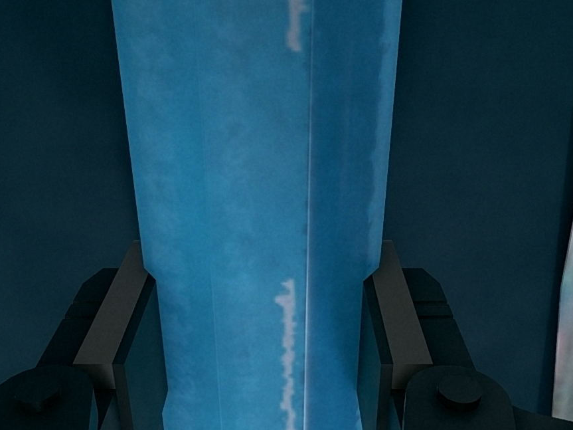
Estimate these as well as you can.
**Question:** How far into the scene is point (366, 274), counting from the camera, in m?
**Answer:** 0.100 m

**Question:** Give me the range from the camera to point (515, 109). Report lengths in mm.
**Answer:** 130 mm

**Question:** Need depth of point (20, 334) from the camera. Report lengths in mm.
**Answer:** 154 mm

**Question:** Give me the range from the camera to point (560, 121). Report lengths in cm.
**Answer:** 13.1 cm

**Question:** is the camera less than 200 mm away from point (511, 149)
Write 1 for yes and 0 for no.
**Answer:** 1

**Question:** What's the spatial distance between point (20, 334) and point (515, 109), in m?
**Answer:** 0.123 m

